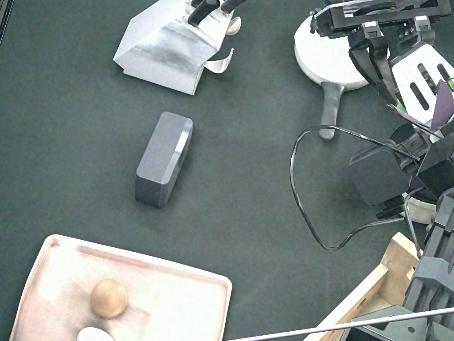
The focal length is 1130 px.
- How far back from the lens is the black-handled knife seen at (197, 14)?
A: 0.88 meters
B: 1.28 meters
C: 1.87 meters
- B
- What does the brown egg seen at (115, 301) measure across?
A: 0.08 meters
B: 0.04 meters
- B
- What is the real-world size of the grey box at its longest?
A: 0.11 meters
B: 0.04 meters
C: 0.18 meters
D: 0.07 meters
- A
